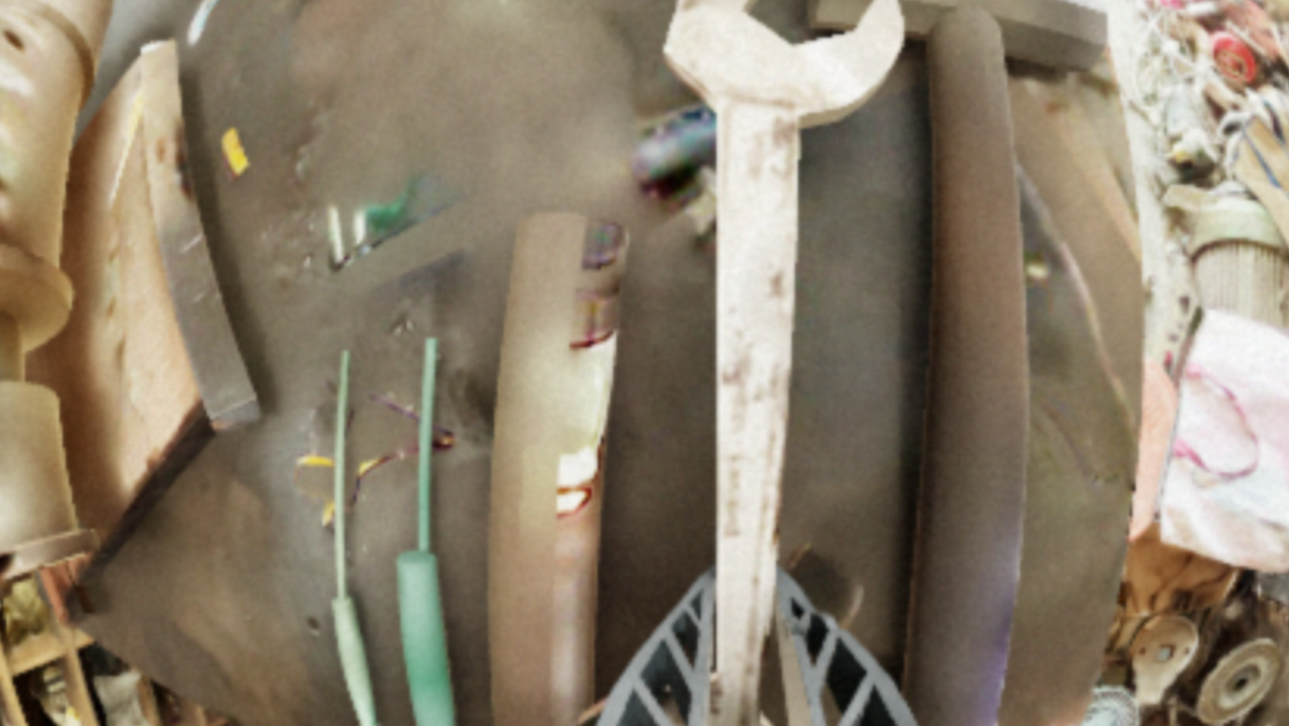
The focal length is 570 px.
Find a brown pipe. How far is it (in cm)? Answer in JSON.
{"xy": [552, 317], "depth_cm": 14.3}
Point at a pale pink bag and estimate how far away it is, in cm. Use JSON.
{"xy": [1262, 420], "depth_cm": 63.5}
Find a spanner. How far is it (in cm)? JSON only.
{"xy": [708, 45], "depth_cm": 11.5}
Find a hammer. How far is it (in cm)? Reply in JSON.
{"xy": [990, 527], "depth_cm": 14.2}
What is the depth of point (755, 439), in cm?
11.8
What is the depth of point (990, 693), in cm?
14.3
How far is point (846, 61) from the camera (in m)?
0.114
